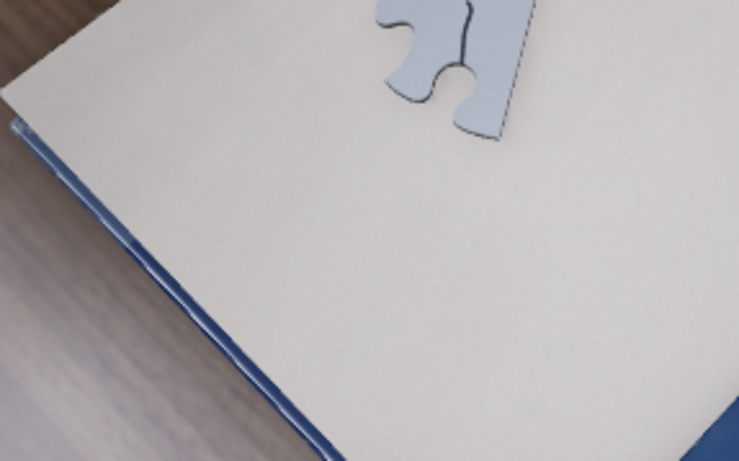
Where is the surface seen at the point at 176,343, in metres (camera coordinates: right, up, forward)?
(-0.040, -0.024, 0.270)

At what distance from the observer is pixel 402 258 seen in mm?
251

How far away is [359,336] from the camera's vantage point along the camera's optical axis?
0.246 m

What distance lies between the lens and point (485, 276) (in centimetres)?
24.8

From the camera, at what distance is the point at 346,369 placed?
24.4 centimetres

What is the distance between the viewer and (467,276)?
24.8cm

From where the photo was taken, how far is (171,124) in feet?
0.873

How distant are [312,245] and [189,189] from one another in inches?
1.13

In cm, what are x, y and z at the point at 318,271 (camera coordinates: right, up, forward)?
(-1.0, -0.8, 25.1)

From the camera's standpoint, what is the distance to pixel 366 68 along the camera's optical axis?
26.7cm

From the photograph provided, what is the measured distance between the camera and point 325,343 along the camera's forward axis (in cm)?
24.6

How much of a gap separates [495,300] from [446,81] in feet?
0.165

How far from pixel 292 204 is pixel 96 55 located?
0.056 m

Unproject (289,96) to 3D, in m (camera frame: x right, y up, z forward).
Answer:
(-0.017, 0.029, 0.266)

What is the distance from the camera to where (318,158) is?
26.0 centimetres

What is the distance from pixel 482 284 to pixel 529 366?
1.9 cm
